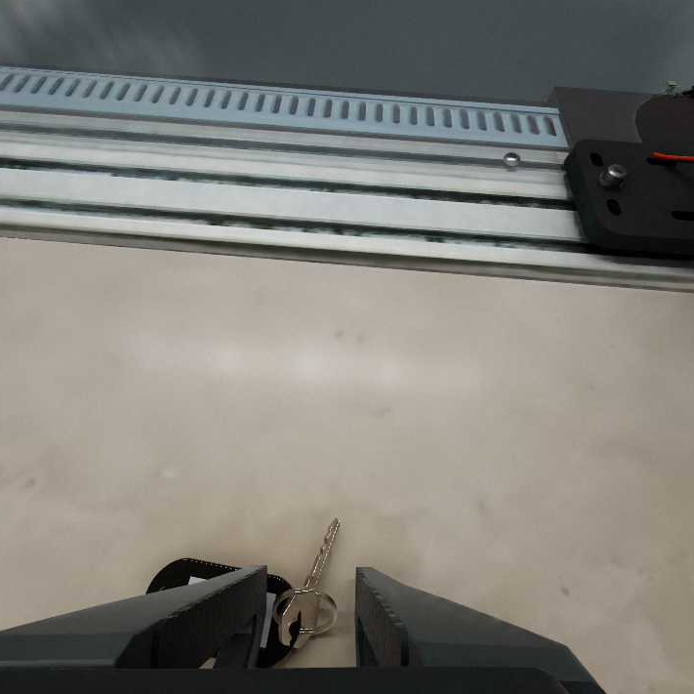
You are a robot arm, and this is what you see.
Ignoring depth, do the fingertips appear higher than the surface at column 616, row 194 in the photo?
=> No.
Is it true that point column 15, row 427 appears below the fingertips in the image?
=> No.
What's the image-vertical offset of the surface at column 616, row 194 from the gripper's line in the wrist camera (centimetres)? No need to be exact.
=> Should be 16 centimeters up.
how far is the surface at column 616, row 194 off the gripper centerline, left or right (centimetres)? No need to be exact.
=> Should be 15 centimeters to the right.
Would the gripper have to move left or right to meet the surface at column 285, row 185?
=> Left, no doubt.
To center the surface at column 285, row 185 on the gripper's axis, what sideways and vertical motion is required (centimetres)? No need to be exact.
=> You'd move 2 centimeters to the left and 18 centimeters up.
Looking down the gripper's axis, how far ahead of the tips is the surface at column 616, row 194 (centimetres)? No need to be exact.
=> Roughly 5 centimeters ahead of the tips.
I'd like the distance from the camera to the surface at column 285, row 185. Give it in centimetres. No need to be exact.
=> Estimated at 20 centimeters.
